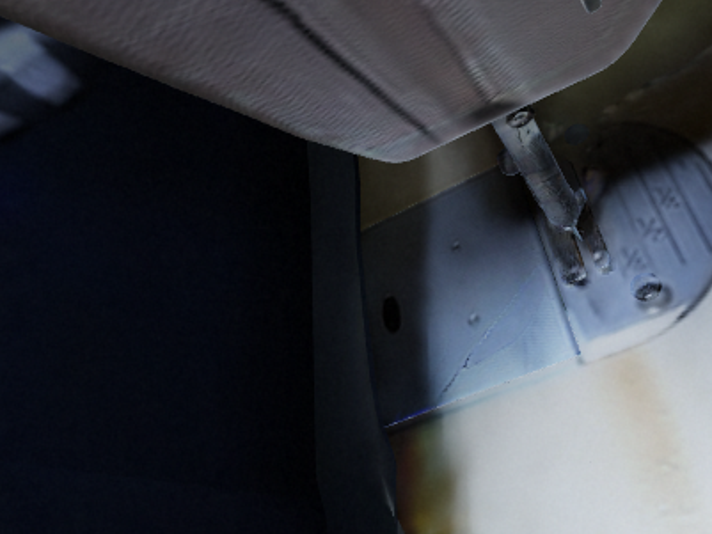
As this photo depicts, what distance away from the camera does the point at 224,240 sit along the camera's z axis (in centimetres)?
15.6

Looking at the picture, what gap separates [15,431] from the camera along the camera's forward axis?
4.12 inches

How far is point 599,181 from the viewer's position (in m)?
0.14

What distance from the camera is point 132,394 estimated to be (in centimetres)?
12.1

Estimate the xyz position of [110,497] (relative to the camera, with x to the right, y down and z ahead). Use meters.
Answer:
(-0.041, 0.040, 0.111)

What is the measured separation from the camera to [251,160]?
0.18 metres

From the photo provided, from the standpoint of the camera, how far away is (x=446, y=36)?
6.7 centimetres

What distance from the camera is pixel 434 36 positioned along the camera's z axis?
0.07m

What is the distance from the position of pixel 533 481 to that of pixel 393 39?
0.10 m

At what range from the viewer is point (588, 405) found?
122mm

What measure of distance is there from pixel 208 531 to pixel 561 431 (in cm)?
7.4

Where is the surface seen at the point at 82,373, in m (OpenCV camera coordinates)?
(-0.048, 0.019, 0.116)

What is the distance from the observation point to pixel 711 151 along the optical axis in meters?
0.13

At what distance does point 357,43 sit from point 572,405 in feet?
0.31

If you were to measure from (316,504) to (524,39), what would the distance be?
111 mm

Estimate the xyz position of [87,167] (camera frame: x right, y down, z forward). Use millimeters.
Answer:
(-55, -22, 135)
